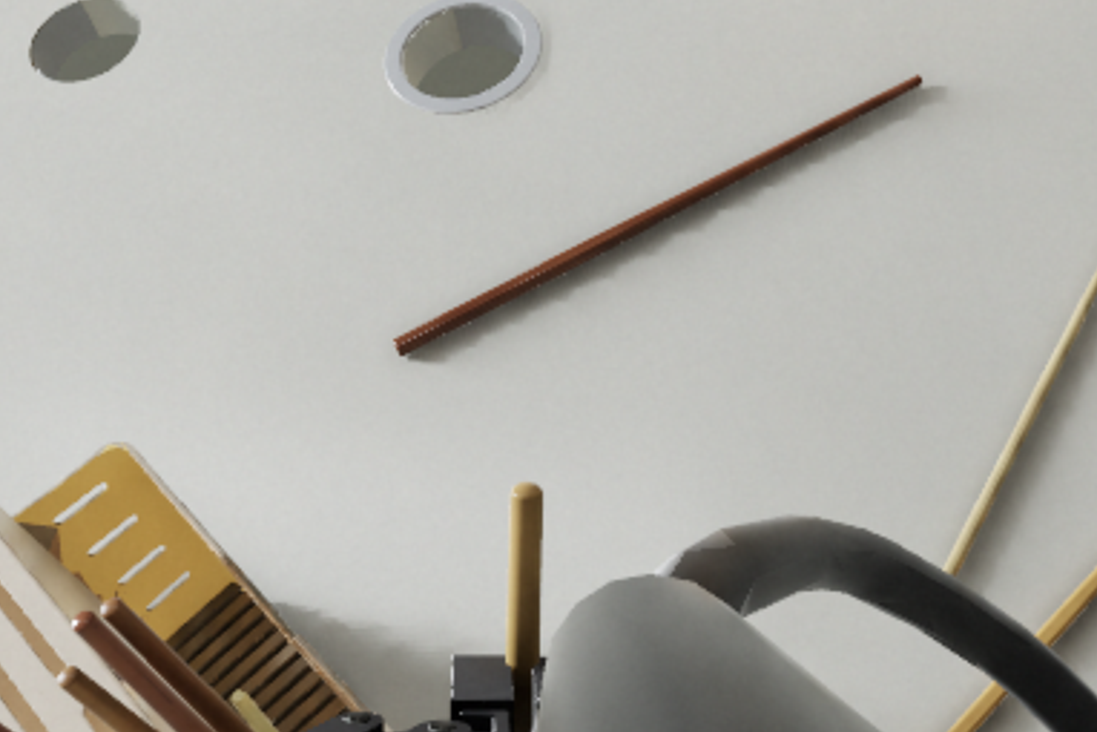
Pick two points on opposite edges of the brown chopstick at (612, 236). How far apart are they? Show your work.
Real size ~ 24.8 cm
Edges: (396, 348), (921, 78)
Size in the image = sqrt((921 - 396)**2 + (348 - 78)**2) = 590 px
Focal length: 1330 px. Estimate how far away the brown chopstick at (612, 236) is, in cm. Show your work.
Distance from the camera = focal length * real size / size in the image = 1330 * 24.8 / 590 = 55.9 cm
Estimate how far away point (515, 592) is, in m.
0.169
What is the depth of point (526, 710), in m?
0.180
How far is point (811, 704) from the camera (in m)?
0.023
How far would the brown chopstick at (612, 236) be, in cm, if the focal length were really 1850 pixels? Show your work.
Distance from the camera = focal length * real size / size in the image = 1850 * 24.8 / 590 = 77.8 cm
